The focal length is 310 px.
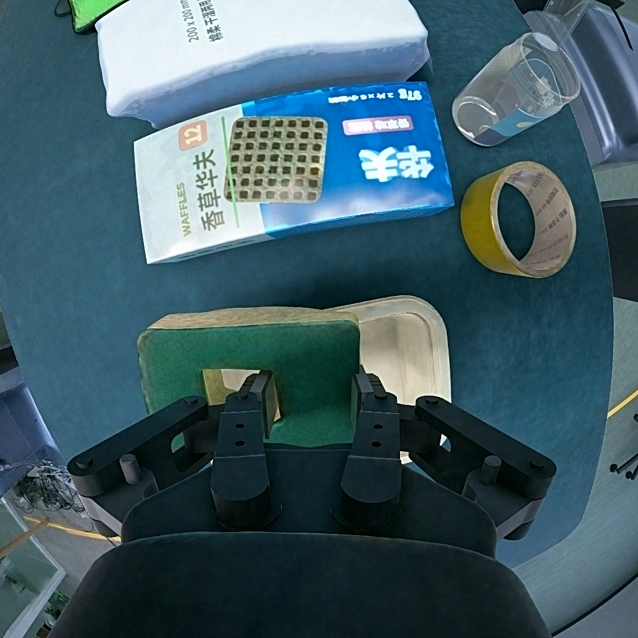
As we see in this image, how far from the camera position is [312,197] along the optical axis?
182mm

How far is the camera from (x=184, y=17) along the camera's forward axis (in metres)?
0.114

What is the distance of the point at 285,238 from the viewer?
0.240m

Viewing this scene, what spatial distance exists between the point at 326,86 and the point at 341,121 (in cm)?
4.5

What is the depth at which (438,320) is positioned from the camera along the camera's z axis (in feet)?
0.627

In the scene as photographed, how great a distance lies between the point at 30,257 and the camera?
23.6cm

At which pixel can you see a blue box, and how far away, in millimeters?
(277, 150), 176 millimeters

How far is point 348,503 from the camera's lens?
5.2cm

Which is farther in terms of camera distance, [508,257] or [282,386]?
[508,257]

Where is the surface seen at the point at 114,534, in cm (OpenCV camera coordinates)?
(-5.9, 6.2, 6.2)

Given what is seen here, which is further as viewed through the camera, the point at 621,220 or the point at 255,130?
the point at 621,220

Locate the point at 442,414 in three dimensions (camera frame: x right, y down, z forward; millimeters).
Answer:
(42, 32, 96)

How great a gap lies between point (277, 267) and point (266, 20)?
0.181 metres

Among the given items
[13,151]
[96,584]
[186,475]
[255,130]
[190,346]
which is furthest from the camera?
[13,151]

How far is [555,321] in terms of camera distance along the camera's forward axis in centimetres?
25.5

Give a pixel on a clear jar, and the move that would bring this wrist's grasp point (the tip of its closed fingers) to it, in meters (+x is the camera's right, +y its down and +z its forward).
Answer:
(493, 101), offset (0.122, -0.182, 0.002)

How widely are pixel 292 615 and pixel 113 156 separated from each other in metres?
0.329

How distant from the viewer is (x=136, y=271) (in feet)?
0.797

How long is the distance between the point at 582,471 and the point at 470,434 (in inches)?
17.63

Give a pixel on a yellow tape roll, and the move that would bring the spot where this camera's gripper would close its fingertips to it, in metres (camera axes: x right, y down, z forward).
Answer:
(551, 252), offset (0.198, -0.089, 0.055)
